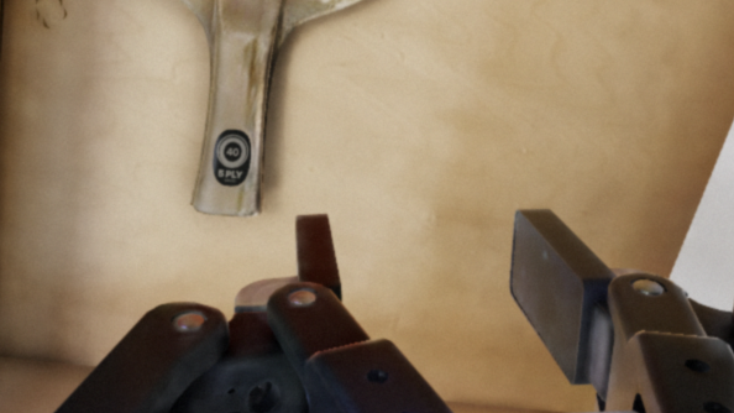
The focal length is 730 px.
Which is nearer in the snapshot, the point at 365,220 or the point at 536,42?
the point at 536,42

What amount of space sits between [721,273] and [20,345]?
0.311 m

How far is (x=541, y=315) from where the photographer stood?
6.22 inches

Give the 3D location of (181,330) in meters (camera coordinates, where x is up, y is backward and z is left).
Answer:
(-0.019, -0.111, 0.029)

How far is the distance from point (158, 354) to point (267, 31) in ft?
0.687

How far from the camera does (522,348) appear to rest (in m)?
0.410

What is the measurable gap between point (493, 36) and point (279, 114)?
10.3 cm

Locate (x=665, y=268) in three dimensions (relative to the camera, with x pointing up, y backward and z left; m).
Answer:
(-0.032, -0.403, -0.155)

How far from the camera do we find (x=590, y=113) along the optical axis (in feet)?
1.170

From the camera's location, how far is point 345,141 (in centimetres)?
34.1

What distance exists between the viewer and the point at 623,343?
0.382ft

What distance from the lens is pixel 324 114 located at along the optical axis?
333mm

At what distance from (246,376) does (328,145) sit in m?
0.231

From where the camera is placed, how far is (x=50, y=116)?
311 millimetres

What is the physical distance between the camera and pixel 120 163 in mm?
326

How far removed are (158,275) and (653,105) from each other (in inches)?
9.95

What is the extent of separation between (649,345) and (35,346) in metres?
0.332

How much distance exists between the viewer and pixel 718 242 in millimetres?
224

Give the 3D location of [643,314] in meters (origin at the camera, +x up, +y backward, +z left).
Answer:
(-0.016, -0.120, -0.042)
